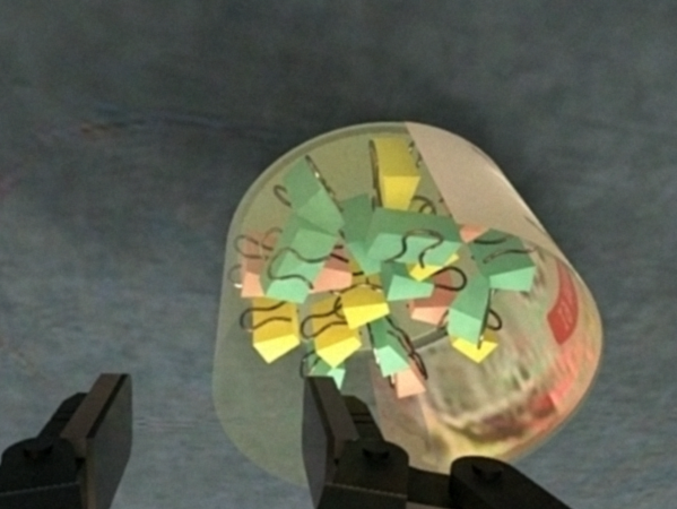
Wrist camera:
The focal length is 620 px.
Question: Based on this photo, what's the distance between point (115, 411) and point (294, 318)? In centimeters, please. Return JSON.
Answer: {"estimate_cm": 6.8}

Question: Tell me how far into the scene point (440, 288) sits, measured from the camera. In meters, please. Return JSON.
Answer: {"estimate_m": 0.183}

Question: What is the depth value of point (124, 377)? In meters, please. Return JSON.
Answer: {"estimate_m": 0.141}

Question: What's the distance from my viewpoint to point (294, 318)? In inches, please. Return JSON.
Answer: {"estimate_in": 7.3}

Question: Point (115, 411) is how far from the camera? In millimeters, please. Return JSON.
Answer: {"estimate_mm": 130}

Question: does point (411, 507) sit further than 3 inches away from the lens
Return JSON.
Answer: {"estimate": true}

